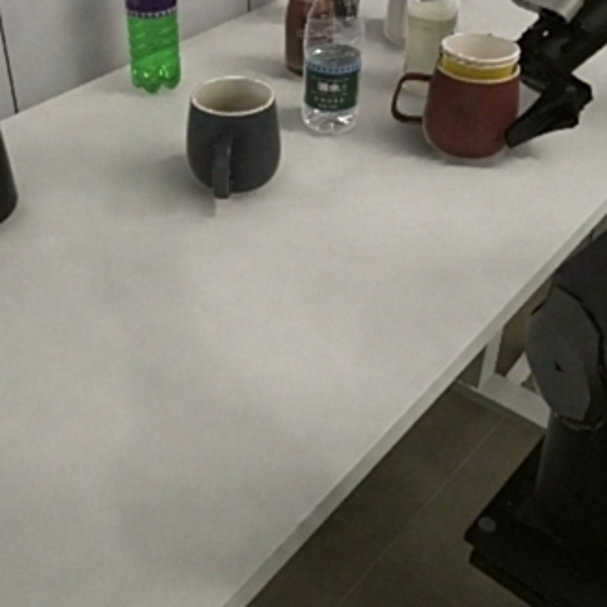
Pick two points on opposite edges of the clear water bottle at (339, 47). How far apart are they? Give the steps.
Physical span ≈ 6.0 cm
Edges: (303, 44), (363, 49)
Span in the image = sqrt((363 - 303)^2 + (49 - 44)^2) = 60 px
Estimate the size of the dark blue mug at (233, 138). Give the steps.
Physical span ≈ 11.7 cm
Edges: (233, 76), (233, 193)
Span in the image = 193 - 76 = 117 px
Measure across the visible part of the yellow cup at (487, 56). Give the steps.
Physical span ≈ 6.9 cm
Edges: (443, 56), (519, 56)
Span in the image = 519 - 443 = 76 px
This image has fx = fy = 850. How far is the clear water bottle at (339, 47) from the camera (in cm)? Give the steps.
Depth = focal length * physical span / span in the image = 850 * 6.0 / 60 = 85.0 cm
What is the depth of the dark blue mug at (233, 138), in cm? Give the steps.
Depth = focal length * physical span / span in the image = 850 * 11.7 / 117 = 85.0 cm
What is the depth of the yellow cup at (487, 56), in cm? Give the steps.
Depth = focal length * physical span / span in the image = 850 * 6.9 / 76 = 77.2 cm
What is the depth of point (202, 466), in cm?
54.3
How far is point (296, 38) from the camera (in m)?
0.989
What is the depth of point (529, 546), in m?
0.456
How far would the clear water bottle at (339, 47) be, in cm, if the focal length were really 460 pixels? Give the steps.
Depth = focal length * physical span / span in the image = 460 * 6.0 / 60 = 46.0 cm
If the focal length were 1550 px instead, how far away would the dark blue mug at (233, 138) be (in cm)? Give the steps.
Depth = focal length * physical span / span in the image = 1550 * 11.7 / 117 = 155.0 cm
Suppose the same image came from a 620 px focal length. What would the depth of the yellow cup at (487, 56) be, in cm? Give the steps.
Depth = focal length * physical span / span in the image = 620 * 6.9 / 76 = 56.3 cm
